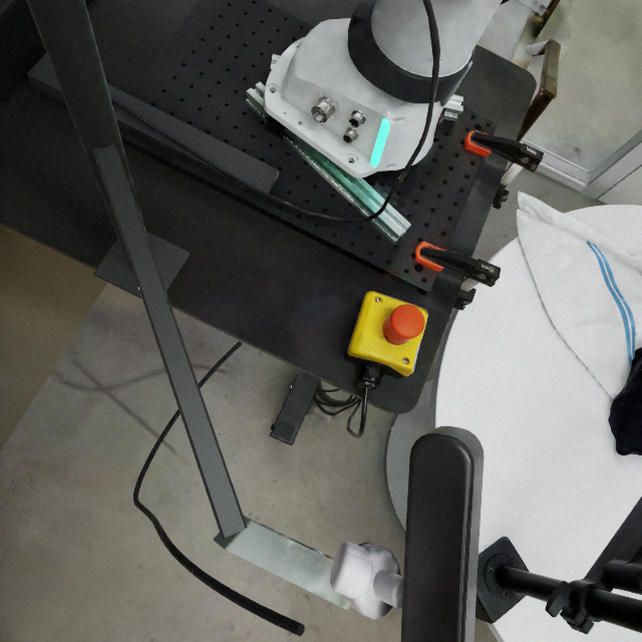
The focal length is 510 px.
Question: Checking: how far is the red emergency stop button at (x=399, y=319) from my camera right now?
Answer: 52.6 cm

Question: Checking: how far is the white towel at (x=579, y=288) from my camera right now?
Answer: 85.6 cm

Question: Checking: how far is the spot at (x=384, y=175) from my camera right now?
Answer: 68.6 cm

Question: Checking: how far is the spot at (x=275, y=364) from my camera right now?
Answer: 145.4 cm

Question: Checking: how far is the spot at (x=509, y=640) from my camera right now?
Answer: 68.0 cm

